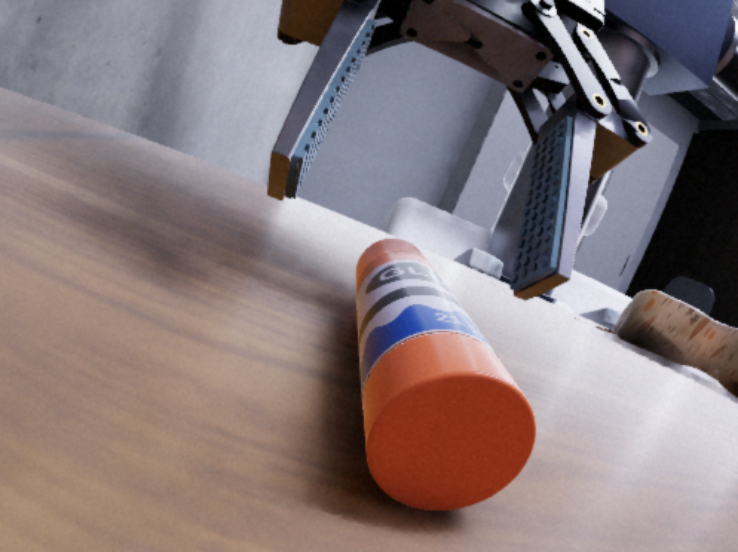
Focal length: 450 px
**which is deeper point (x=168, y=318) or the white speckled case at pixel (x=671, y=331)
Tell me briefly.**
That's the white speckled case at pixel (x=671, y=331).

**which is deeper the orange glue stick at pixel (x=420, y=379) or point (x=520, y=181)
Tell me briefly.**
That's point (x=520, y=181).

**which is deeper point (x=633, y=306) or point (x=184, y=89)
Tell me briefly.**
That's point (x=184, y=89).

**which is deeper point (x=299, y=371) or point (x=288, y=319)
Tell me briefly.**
That's point (x=288, y=319).

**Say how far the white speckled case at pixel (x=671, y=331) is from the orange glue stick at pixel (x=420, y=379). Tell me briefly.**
Best guess: 38.3 centimetres.

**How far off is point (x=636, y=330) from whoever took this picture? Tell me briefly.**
Approximately 34.7 centimetres.

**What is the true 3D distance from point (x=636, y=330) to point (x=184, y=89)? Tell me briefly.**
The distance is about 89.0 centimetres.

